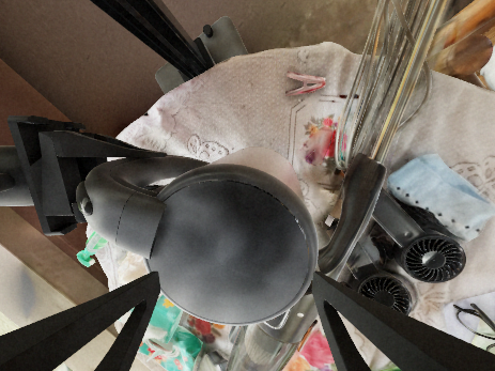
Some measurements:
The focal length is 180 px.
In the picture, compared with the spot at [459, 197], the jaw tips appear lower.
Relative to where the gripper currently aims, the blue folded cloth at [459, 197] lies 33 centimeters right and 0 centimeters up.
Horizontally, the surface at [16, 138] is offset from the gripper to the left.
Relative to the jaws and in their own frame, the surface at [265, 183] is 2 centimeters right, 6 centimeters up and 1 centimeter forward.
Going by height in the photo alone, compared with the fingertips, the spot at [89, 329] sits lower.
